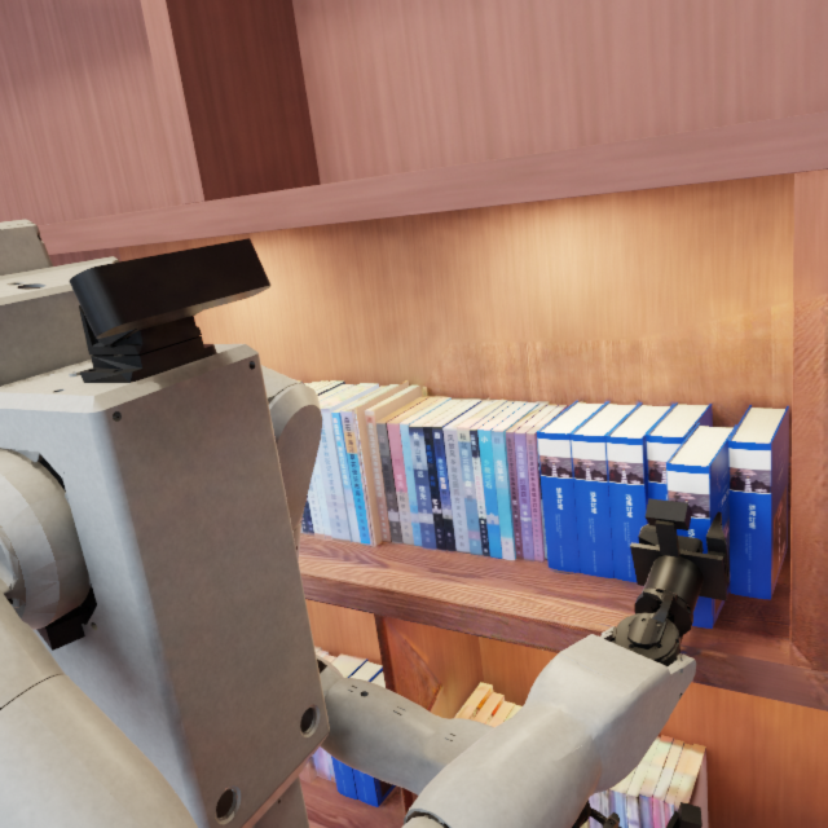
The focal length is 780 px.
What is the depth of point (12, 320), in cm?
66.7
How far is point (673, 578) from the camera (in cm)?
85.1
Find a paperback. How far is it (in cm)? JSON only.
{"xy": [395, 537], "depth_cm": 128.8}
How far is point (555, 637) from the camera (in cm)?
101.8
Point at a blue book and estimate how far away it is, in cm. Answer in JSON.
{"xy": [753, 466], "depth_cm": 95.1}
